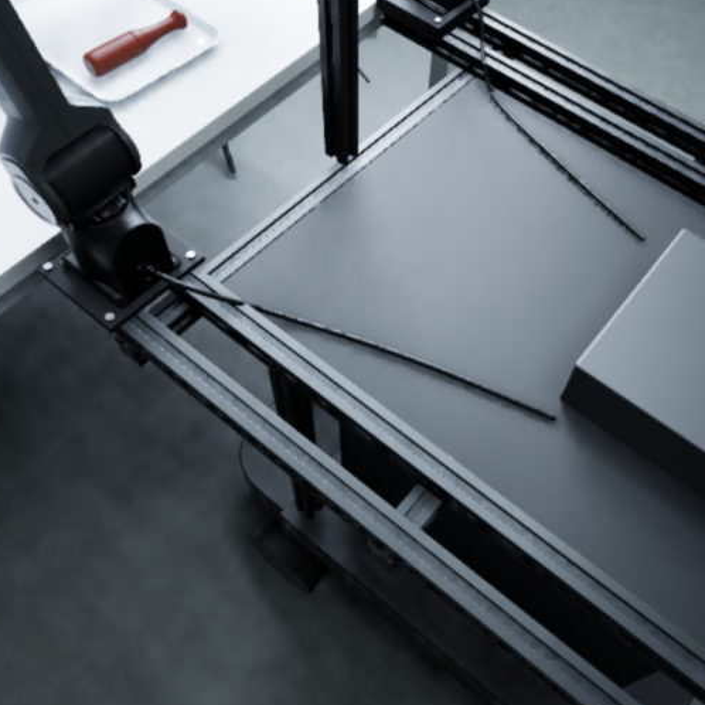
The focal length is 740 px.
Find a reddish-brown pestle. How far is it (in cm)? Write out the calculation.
Location: (99, 67)
Opposite edges: (86, 69), (185, 15)
Apparent size = √((185 - 86)² + (69 - 15)²) = 113 px
Actual size ≈ 14.5 cm
Distance from the camera = focal length × actual size / apparent size = 740 × 14.5 / 113 = 95.0 cm
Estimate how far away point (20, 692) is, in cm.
121.4
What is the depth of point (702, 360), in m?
0.72
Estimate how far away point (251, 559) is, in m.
1.36
